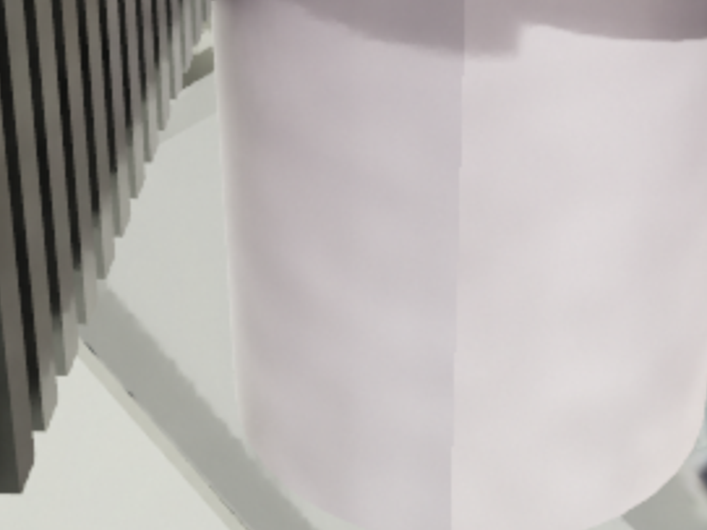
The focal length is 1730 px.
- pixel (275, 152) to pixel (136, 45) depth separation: 26 mm
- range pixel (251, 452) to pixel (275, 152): 220 mm
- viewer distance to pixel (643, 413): 124 mm
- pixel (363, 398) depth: 120 mm
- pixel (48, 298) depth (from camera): 71 mm
